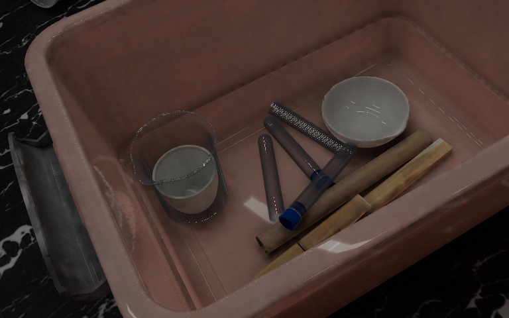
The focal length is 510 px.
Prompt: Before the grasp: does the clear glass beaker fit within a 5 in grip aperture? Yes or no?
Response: yes

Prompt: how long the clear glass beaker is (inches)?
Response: 3.3

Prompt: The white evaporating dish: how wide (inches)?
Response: 2.6

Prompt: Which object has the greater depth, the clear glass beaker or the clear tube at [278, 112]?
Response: clear tube

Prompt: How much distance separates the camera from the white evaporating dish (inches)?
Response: 16.0

